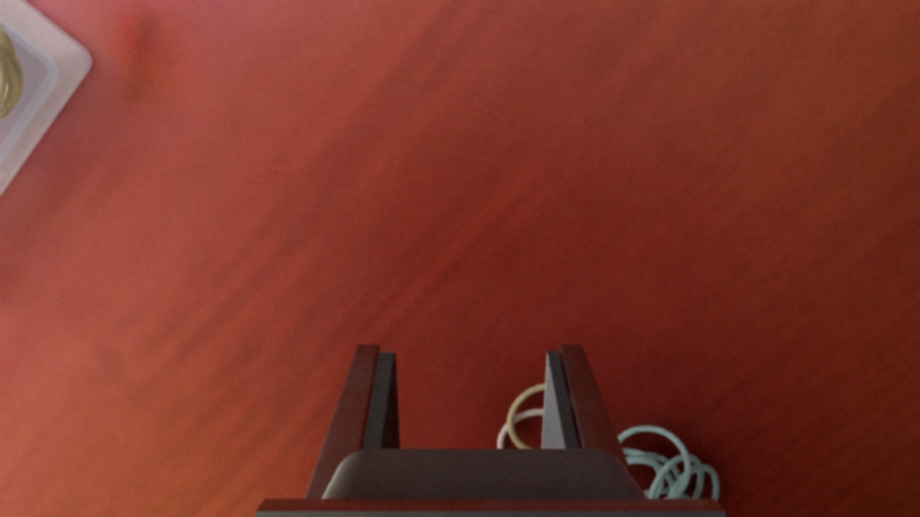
Check: the cream hair tie at [518, 402] lies to the left of the end effector? Yes or no? no
left/right + up/down from the tool axis to the light blue hair tie at [679, 446]
(Unit: cm) right by 5.3; down by 3.7
Within 4 cm, is the end effector aimed at the surface at [728, 150]? Yes or no? no
How far forward along the tool axis does the cream hair tie at [518, 402] sit relative to the gripper's fingertips (cm)? Just the number. 3.4
Say whether the surface at [272, 99] is left of the gripper. Yes or no? yes
How far does the hand need to go straight ahead to be even with the light blue hair tie at [679, 446] (cm)? Just the number. 3.0
Determine if the surface at [403, 48] is positioned left of the end effector. Yes or no? yes
